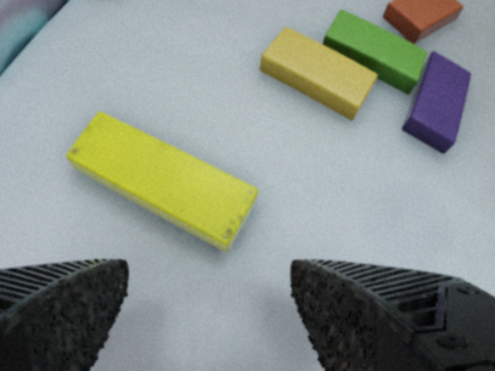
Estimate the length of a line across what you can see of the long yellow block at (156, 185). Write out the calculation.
Actual size ≈ 3.2 cm
Opposite edges: (145, 207), (177, 148)
Size in the image = √((177 − 145)² + (207 − 148)²) = 67 px
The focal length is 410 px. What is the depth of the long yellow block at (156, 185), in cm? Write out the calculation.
Depth = focal length × actual size ÷ size in the image = 410 × 3.2 ÷ 67 = 19.6 cm
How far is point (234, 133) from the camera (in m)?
0.209
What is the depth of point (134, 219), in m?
0.193
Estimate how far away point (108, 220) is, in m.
0.193
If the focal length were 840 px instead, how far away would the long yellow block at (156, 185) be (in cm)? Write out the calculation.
Depth = focal length × actual size ÷ size in the image = 840 × 3.2 ÷ 67 = 40.1 cm
